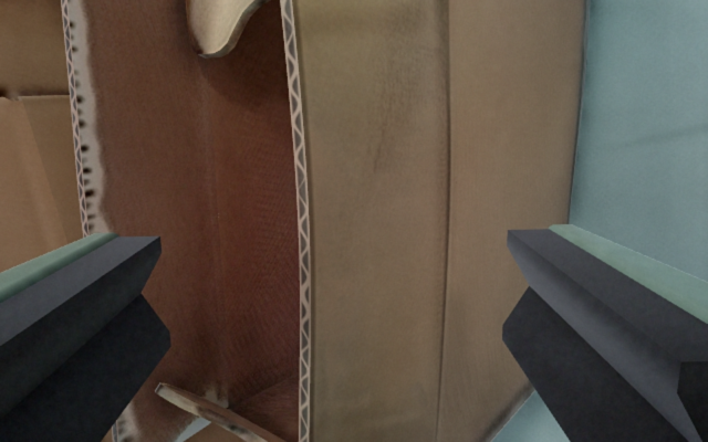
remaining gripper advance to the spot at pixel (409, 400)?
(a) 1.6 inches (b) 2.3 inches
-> (a)
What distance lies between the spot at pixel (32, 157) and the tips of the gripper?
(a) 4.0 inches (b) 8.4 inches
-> (b)
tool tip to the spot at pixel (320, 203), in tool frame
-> left 0.1 inches / up 0.5 inches / forward 0.6 inches
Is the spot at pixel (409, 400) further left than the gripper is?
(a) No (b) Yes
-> (a)
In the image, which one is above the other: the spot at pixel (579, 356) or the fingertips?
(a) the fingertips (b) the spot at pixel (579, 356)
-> (a)
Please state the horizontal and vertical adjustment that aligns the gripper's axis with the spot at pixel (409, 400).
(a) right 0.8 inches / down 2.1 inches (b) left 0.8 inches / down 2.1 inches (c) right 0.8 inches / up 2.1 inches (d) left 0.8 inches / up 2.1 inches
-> (a)
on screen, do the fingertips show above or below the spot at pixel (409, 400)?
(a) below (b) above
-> (b)
